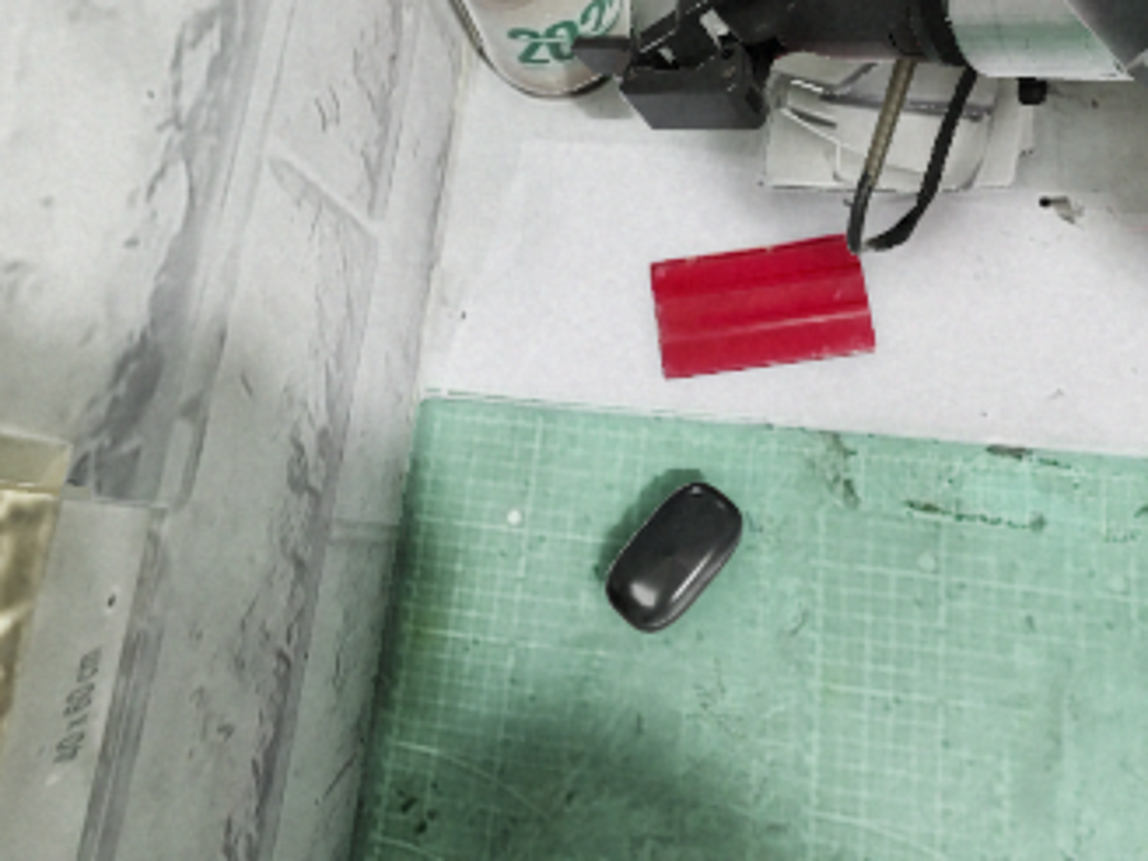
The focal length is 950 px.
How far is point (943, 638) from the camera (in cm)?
41.5
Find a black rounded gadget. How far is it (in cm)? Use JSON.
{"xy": [645, 572], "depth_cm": 41.7}
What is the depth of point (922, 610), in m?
0.420
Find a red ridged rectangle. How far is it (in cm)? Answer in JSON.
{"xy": [820, 306], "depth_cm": 46.3}
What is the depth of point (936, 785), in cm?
40.0
